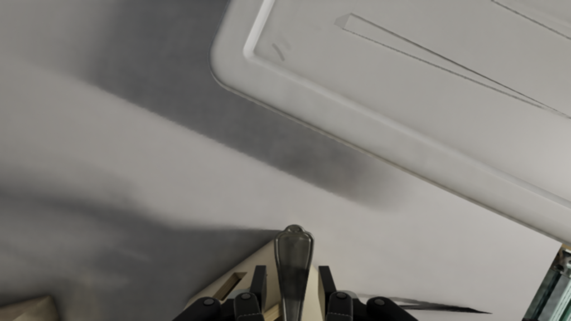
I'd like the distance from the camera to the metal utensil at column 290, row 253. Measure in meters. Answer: 0.19 m.
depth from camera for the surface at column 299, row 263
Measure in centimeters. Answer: 19 cm.
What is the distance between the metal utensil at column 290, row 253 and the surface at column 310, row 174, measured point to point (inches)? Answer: 6 in.
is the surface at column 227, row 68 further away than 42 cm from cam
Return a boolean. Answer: False
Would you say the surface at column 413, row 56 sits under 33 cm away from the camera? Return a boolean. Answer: True
